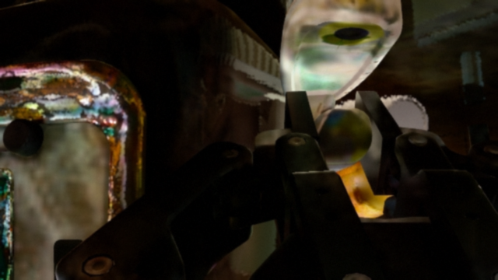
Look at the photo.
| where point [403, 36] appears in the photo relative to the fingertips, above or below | above |
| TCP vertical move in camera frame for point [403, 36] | up |
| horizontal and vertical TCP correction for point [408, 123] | right by 10.6 cm, then down by 9.7 cm |
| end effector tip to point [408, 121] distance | 23.3 cm |
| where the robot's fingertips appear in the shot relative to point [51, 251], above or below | above |
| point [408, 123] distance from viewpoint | 38.7 cm |
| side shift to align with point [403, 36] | right by 4.3 cm |
